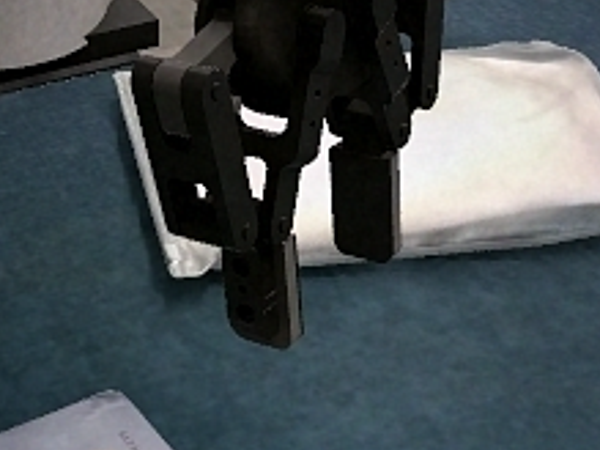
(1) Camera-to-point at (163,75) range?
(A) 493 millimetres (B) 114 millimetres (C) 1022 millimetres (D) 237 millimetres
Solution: A
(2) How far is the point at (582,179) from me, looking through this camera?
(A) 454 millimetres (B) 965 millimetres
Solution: B
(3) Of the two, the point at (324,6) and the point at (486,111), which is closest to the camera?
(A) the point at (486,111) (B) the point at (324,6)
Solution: B
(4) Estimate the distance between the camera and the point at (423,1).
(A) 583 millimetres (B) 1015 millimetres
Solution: A
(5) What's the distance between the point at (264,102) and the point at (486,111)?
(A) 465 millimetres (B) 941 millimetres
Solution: A
